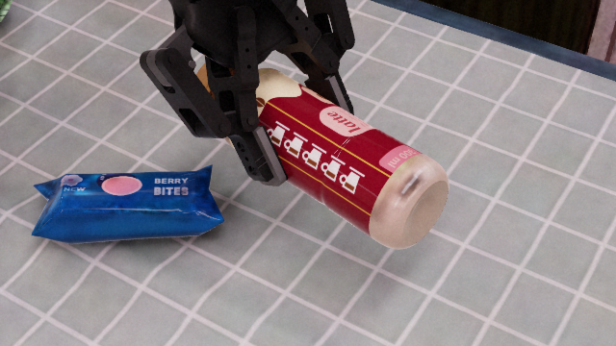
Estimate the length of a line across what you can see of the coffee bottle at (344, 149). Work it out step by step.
True span ≈ 5.3 cm
Edges: (316, 199), (362, 120)
Apparent span = √((362 − 316)² + (199 − 120)²) = 91 px
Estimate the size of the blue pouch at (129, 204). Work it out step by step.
True span ≈ 10.8 cm
Edges: (42, 211), (214, 199)
Apparent span = √((214 − 42)² + (211 − 199)²) = 172 px
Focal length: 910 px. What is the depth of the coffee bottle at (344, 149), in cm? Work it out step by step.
Distance = focal length × true span ÷ apparent span = 910 × 5.3 ÷ 91 = 53.0 cm
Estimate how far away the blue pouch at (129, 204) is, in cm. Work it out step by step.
Distance = focal length × true span ÷ apparent span = 910 × 10.8 ÷ 172 = 57.1 cm
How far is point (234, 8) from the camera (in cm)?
49.8
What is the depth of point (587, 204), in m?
0.61
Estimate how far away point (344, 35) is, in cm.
55.0
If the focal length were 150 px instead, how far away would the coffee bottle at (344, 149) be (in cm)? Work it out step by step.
Distance = focal length × true span ÷ apparent span = 150 × 5.3 ÷ 91 = 8.7 cm
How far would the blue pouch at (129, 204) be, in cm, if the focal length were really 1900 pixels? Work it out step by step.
Distance = focal length × true span ÷ apparent span = 1900 × 10.8 ÷ 172 = 119.3 cm
